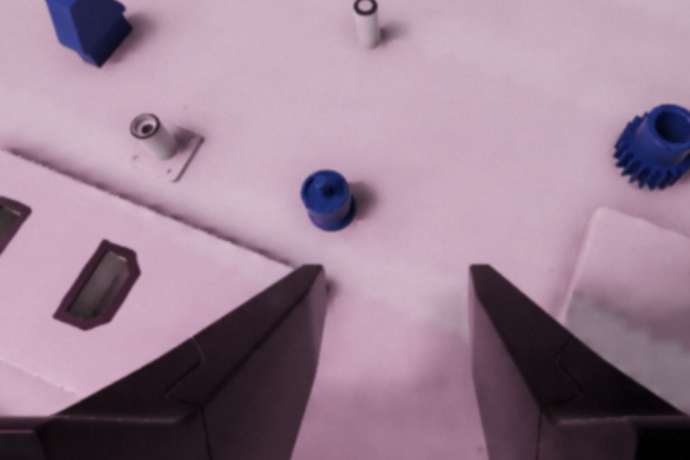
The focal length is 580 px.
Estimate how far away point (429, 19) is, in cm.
20.8
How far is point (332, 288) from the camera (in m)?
0.167
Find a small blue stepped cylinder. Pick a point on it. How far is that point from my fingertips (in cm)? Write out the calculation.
Where the fingertips would meet: at (397, 288), depth ≈ 11.8 cm
Small blue stepped cylinder: at (328, 190), depth ≈ 16.2 cm
Forward = object depth - fingertip depth = 16.2 - 11.8 = 4.4 cm
Right of the fingertips ≈ -2.2 cm
Down from the fingertips ≈ -1.9 cm
Distance = √(forward² + right² + down²) = √(4.4² + (-2.2)² + (-1.9)²) = 5.3 cm
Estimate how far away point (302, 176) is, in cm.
18.2
